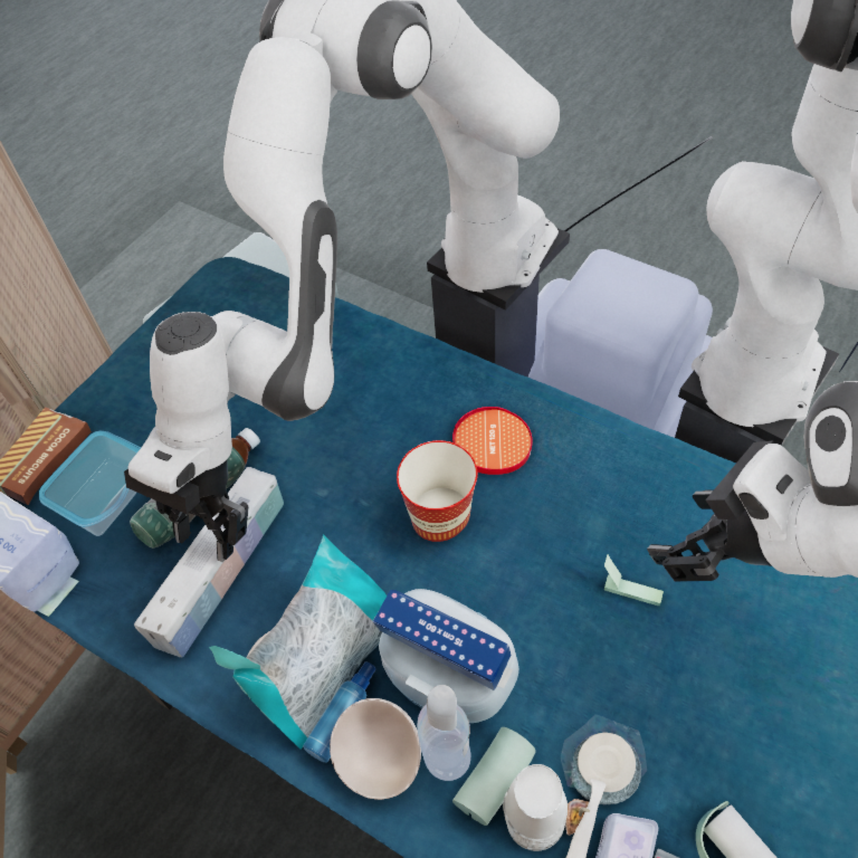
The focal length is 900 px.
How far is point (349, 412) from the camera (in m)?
1.435
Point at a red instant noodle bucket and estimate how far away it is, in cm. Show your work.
Pixel: (437, 513)
Opposite edges: (425, 442), (458, 533)
Apparent size = sqrt((458 - 425)^2 + (533 - 442)^2) = 97 px
Physical size: about 14.1 cm
Distance = focal length * physical size / apparent size = 900 * 14.1 / 97 = 130.8 cm
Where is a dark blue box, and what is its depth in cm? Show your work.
Pixel: (480, 648)
Opposite edges: (382, 605), (504, 669)
Apparent size = sqrt((504 - 382)^2 + (669 - 605)^2) = 138 px
Physical size: about 16.2 cm
Distance = focal length * physical size / apparent size = 900 * 16.2 / 138 = 105.7 cm
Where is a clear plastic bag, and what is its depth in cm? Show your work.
Pixel: (318, 620)
Opposite edges: (252, 700), (373, 580)
Apparent size = sqrt((373 - 252)^2 + (700 - 580)^2) = 170 px
Physical size: about 21.4 cm
Distance = focal length * physical size / apparent size = 900 * 21.4 / 170 = 113.3 cm
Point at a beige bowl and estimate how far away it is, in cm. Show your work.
Pixel: (364, 754)
Opposite edges: (375, 698), (375, 798)
Apparent size = 798 - 698 = 100 px
Physical size: about 11.4 cm
Distance = focal length * physical size / apparent size = 900 * 11.4 / 100 = 102.6 cm
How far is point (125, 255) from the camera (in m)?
2.819
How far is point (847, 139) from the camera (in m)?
0.969
